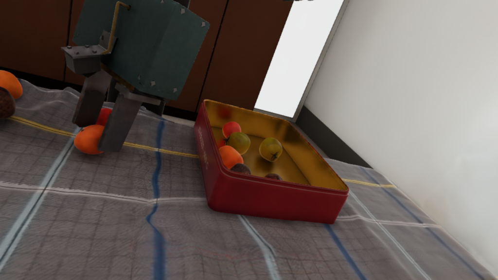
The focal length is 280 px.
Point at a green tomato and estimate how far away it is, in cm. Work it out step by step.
Position in the image: (268, 145)
Edges: (261, 143), (280, 155)
Apparent span = sqrt((280 - 261)^2 + (155 - 143)^2) = 22 px
Real span ≈ 3.6 cm
Distance = focal length * real span / apparent span = 280 * 3.6 / 22 = 45.8 cm
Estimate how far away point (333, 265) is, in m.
0.301
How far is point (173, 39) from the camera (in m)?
0.250
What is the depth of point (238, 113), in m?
0.528
